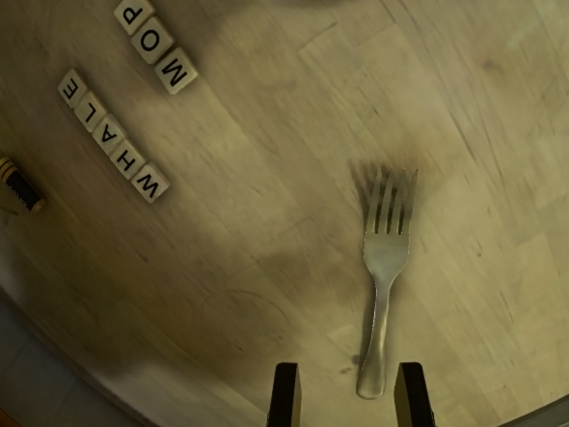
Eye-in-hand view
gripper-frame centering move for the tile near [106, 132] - 137 mm to the left and 66 mm up
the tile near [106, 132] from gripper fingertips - 183 mm
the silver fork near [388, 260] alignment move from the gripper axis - 27 mm to the right and 17 mm down
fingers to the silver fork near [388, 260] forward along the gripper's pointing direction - 95 mm
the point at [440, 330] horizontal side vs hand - right
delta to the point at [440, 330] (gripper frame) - 71 mm to the right, 81 mm down and 95 mm forward
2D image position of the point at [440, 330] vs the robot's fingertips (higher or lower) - higher
